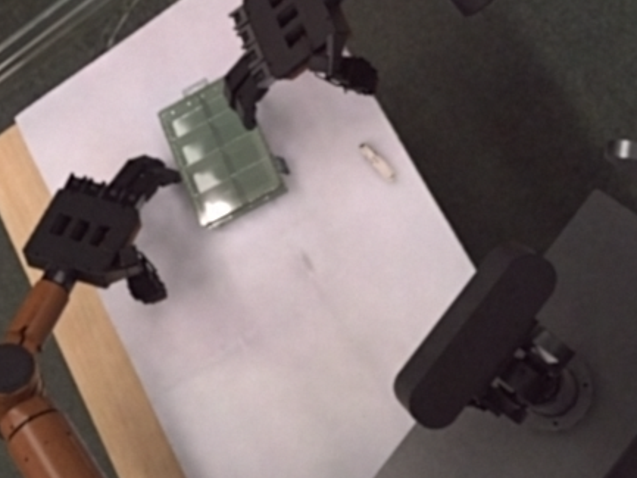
Pixel (499, 130) is at a depth of 2.5 m.
The range from the camera to pixel (334, 165) is 1.9 m.
Pixel (56, 127) lies at roughly 2.0 m from the camera.
Measured from the camera, the closer of pixel (280, 250) and pixel (425, 141) is pixel (280, 250).
